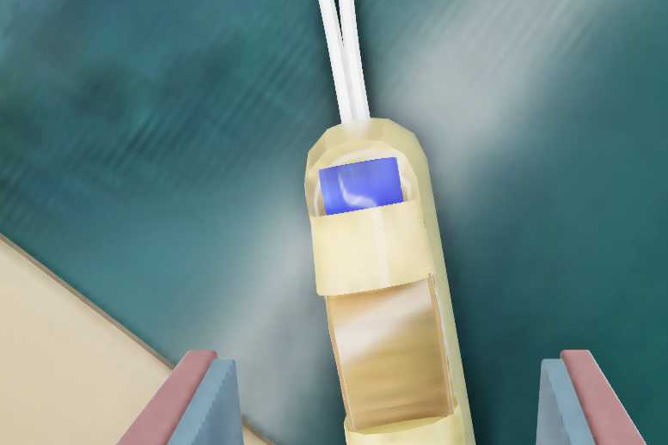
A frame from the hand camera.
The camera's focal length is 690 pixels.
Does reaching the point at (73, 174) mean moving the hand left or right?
Left.

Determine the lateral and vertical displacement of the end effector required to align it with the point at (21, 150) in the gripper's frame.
0.091 m to the left, 0.024 m up.

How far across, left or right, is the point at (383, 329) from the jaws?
0.002 m to the left.

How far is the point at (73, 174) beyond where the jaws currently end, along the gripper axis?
Around 0.069 m.

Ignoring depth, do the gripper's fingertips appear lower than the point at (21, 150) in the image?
Yes.

